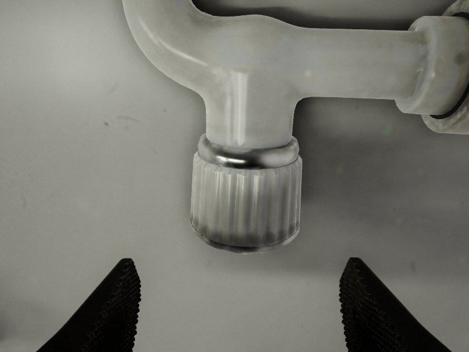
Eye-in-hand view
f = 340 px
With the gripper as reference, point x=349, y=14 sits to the right.
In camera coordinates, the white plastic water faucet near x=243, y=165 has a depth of 0.099 m.
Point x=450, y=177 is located 0.096 m from the end effector's fingertips.
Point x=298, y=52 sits 0.068 m from the gripper's fingertips.
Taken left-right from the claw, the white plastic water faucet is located 0.001 m to the right.
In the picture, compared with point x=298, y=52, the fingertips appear lower.
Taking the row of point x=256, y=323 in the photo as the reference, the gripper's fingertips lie above it.
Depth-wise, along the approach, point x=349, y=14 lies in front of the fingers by 0.053 m.
